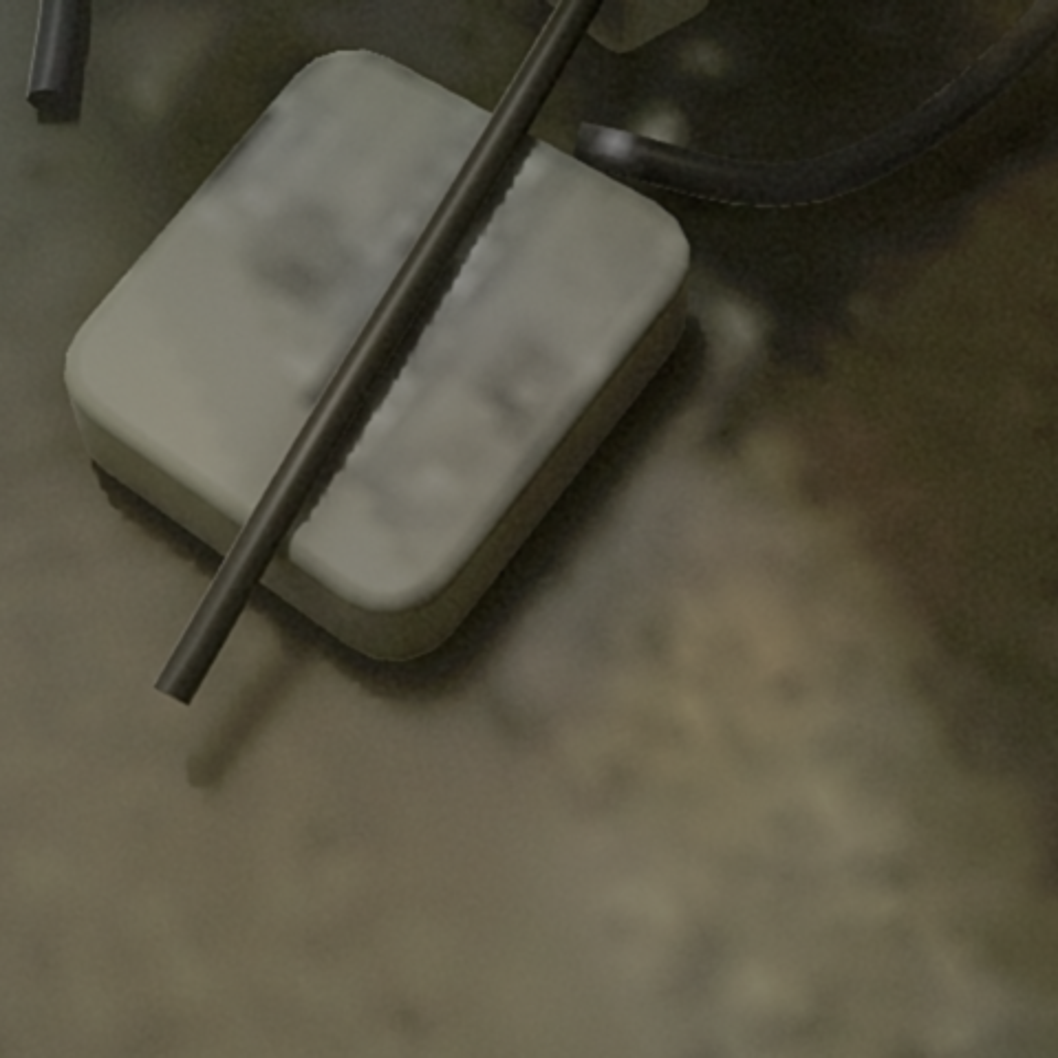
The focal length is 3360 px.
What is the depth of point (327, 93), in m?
0.57
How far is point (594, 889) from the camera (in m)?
0.54
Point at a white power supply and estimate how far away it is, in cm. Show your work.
Position in the image: (400, 437)
Edges: (84, 438), (689, 264)
Apparent size = sqrt((689 - 84)^2 + (438 - 264)^2) = 630 px
Real size ≈ 10.4 cm
Distance from the camera = focal length * real size / apparent size = 3360 * 10.4 / 630 = 55.5 cm
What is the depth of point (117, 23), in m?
0.61
